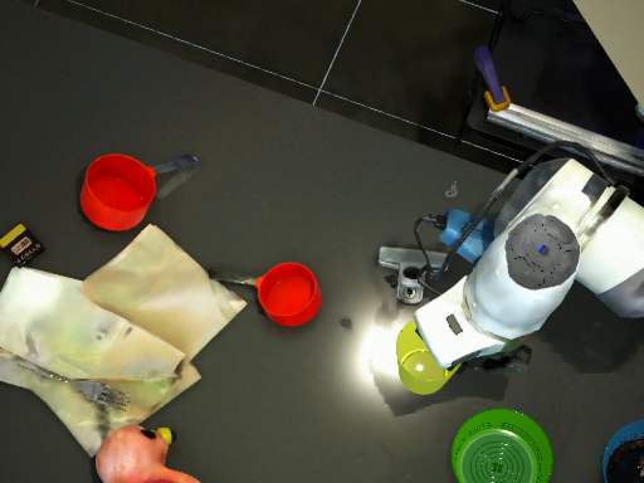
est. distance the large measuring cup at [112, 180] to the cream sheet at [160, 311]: 0.19 m.
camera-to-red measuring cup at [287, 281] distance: 1.94 m.
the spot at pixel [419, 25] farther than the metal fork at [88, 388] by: 1.29 m.
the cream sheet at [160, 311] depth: 1.91 m.
